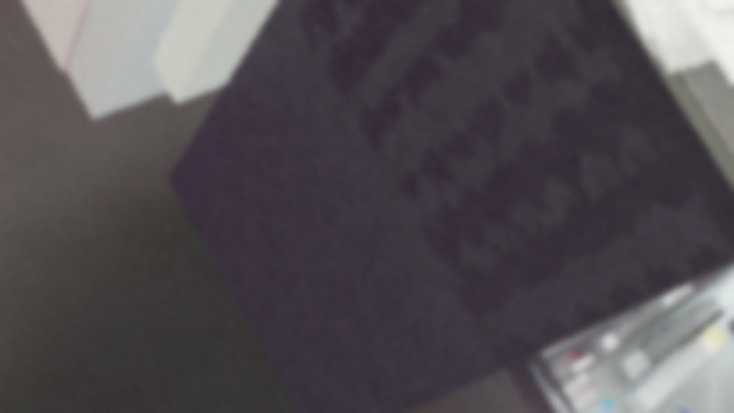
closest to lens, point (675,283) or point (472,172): Point (675,283)
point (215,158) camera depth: 1391 millimetres
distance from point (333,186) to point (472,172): 242 millimetres
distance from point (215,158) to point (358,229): 297 millimetres
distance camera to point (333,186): 1186 millimetres
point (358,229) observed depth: 1178 millimetres
